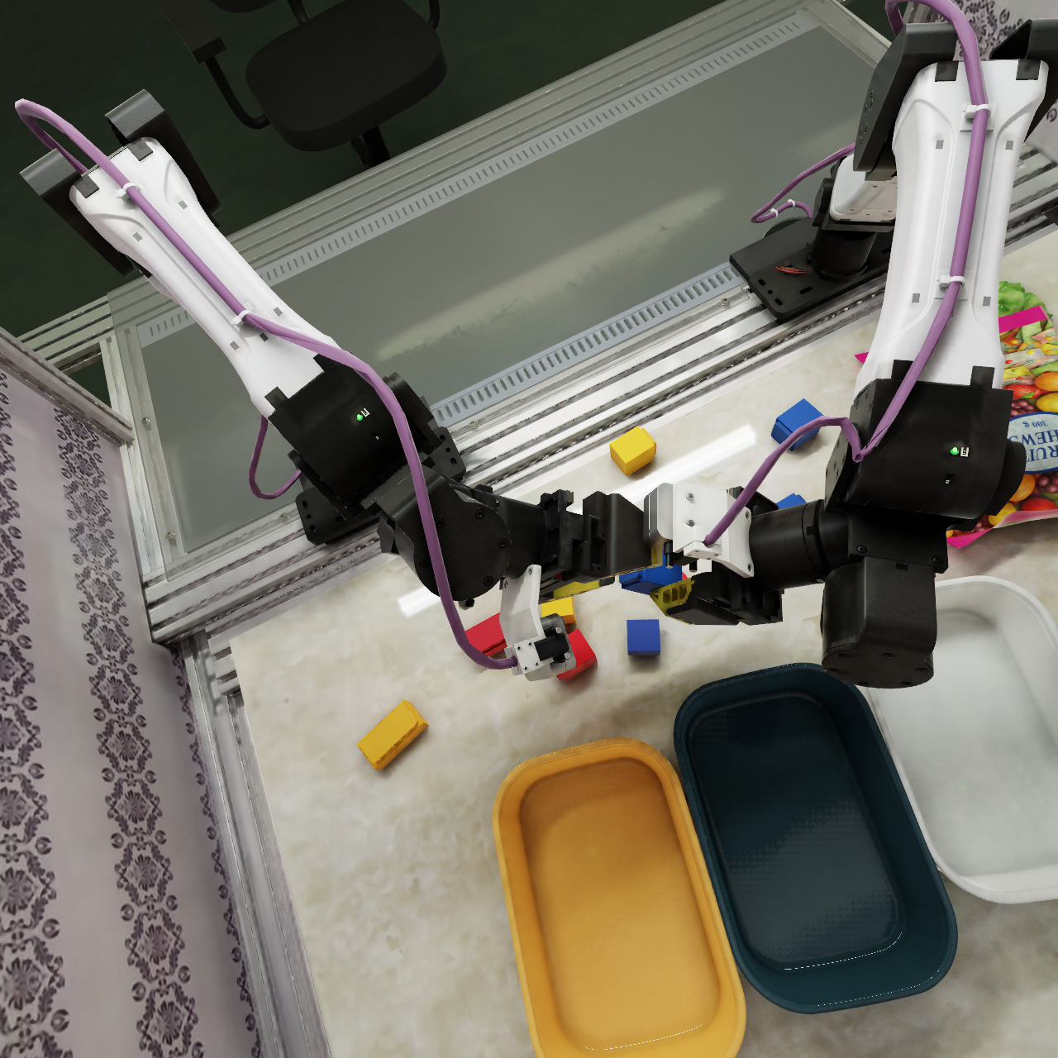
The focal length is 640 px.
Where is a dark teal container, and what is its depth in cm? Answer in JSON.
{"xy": [819, 808], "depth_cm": 56.9}
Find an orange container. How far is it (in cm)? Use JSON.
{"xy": [612, 870], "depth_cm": 57.6}
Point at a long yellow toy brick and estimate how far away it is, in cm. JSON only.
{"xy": [379, 745], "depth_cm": 63.4}
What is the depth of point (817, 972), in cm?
51.8
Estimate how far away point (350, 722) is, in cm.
67.2
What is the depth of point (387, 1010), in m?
0.57
